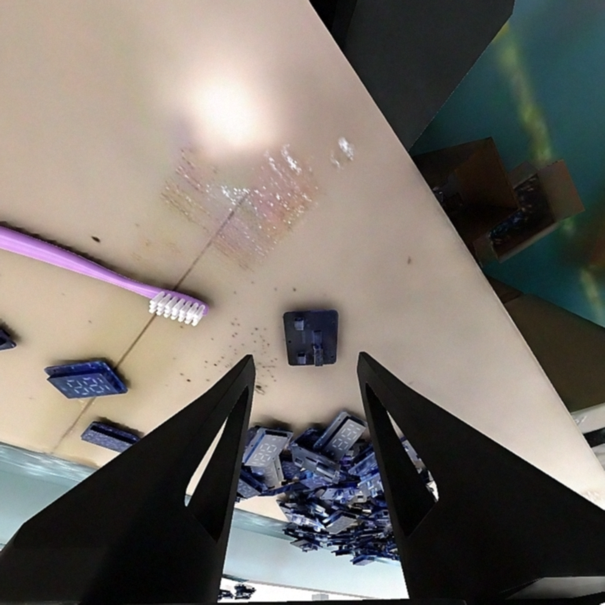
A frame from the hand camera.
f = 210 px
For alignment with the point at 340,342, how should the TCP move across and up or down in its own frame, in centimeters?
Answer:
Aligning the claw with the point at 340,342 in the gripper's frame takes 2.4 centimetres right and 1.2 centimetres down.
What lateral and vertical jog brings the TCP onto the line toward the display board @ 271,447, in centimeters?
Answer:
2.9 centimetres left and 11.7 centimetres down, then it's aligned.
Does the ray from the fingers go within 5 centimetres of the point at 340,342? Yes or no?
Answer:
Yes.
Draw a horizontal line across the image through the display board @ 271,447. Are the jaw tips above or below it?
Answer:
In the image, the jaw tips are above the display board @ 271,447.
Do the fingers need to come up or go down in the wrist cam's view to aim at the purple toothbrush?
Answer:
It has to go up to point at the purple toothbrush.
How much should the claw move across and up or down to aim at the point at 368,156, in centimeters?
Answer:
2.7 centimetres right and 9.1 centimetres up, roughly.
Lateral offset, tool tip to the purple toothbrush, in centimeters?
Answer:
I'd say 6.7 centimetres left.
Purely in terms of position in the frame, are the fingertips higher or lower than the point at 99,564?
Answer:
In the frame, the fingertips appear higher than the point at 99,564.
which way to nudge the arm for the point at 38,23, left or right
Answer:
Pretty sure it's left.
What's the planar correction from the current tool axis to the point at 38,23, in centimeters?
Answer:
To center the point at 38,23 on the tool axis, the gripper moves 9.0 centimetres left and 12.7 centimetres up.
